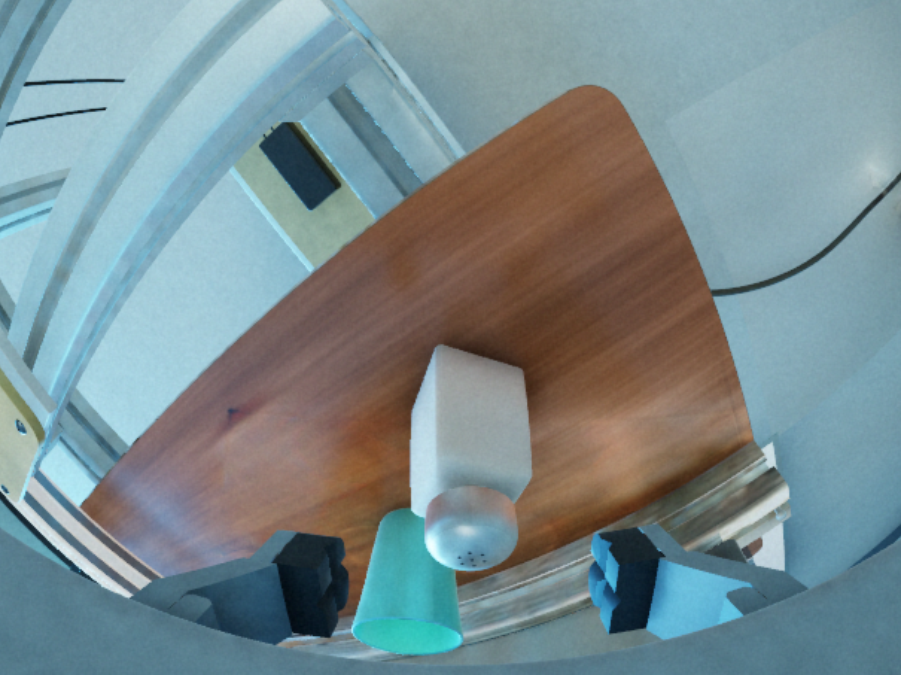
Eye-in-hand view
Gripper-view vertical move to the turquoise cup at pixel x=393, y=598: down
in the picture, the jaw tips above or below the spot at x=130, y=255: below
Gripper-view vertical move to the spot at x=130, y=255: up
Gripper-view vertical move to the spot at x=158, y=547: down
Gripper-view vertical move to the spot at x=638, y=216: up
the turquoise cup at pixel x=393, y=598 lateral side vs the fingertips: left
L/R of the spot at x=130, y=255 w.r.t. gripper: left
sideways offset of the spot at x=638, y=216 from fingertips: 6.1 centimetres right
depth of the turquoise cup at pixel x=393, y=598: 14.3 centimetres
